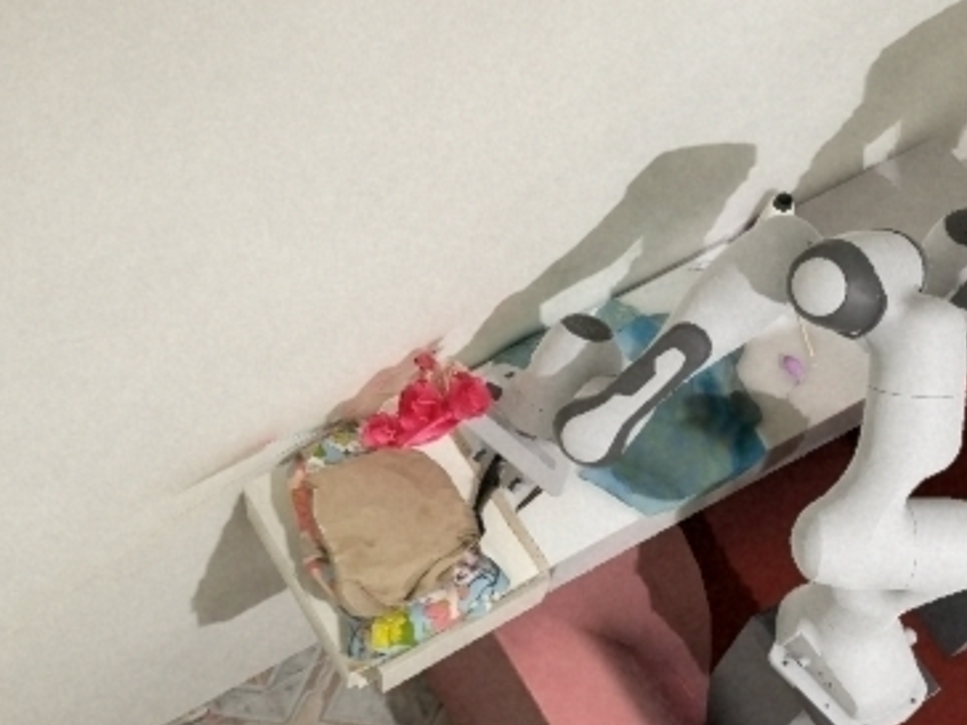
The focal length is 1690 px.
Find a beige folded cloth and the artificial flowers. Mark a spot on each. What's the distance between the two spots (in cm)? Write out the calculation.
Beige folded cloth: at (389, 503), depth ≈ 236.8 cm
Artificial flowers: at (447, 391), depth ≈ 232.0 cm
Offset across the image ≈ 17.3 cm
Depth offset = 236.8 − 232.0 = 4.8 cm
Straight-line distance = √(offset across the image² + depth offset²) = √(17.3² + 4.8²) = 18.0 cm
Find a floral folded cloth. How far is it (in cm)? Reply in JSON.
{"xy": [370, 646], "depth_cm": 233.1}
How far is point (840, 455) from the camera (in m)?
2.969
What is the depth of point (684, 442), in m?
2.478
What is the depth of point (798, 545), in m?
2.036
